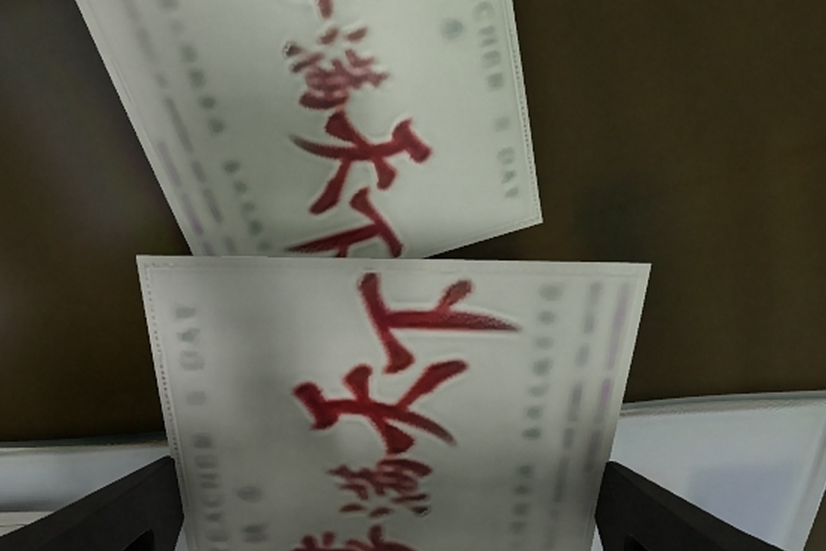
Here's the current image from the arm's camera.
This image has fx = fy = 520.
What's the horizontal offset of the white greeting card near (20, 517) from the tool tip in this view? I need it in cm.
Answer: 10.3 cm to the left.
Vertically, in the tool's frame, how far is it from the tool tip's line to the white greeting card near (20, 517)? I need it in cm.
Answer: 3.1 cm down.
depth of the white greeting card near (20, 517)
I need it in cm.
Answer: Roughly 14.4 cm.
